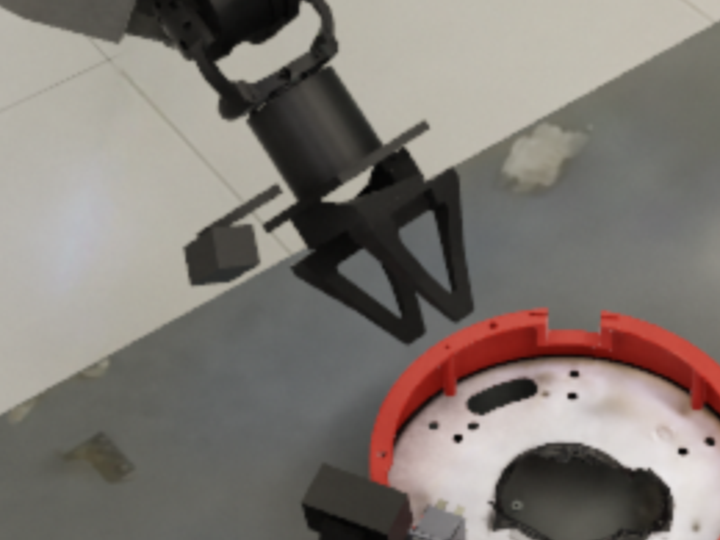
Measure how far point (203, 516) and the round base plate @ (635, 383) are from each other. Tell me briefly.
Between point (203, 516) and the round base plate @ (635, 383), the distance is 27 cm.
So how far away from us is the round base plate @ (635, 383) in this picture? Tell me briefly.
In this image, the depth of the round base plate @ (635, 383) is roughly 124 cm.
Depth estimate for point (469, 242), please. Tell me briefly.
From the lens, point (469, 242) is about 137 cm away.
Point (375, 289) and point (666, 203): distance? Tell me briefly.
The vector from point (375, 289) to point (666, 203) has a length of 20 cm.
Looking at this photo, what's the depth of point (281, 463)? Tell me briefly.
The z-distance from the camera to point (281, 463) is 126 cm.
